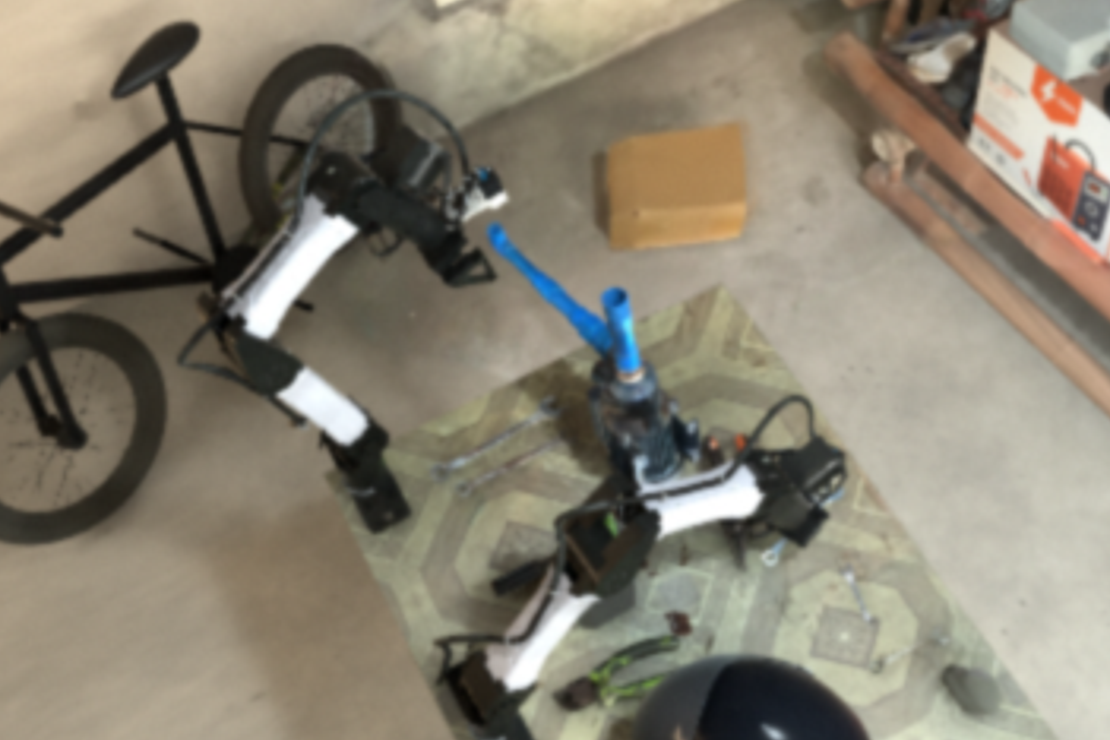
How wide is the cardboard box at (709, 185)?
Edge to edge, the cardboard box at (709, 185) spans 0.36 m.
